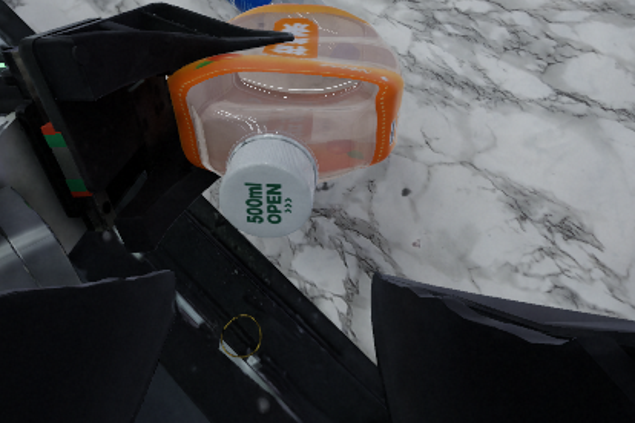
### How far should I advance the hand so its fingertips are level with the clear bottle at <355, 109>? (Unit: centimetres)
Around 6.7 cm

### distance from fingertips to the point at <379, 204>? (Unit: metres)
Around 0.271 m

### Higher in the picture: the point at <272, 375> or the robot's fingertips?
The robot's fingertips

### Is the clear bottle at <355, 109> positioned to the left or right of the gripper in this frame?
Right

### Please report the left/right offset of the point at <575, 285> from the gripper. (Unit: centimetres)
23.7 cm right

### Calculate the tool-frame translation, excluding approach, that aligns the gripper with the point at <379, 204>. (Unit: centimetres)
7.6 cm right; 13.7 cm down

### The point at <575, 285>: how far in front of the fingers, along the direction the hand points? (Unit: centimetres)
Around 15.2 cm

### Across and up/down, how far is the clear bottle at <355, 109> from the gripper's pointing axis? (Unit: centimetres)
2.7 cm right; 1.6 cm up

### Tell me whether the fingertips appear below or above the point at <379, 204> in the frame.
Below

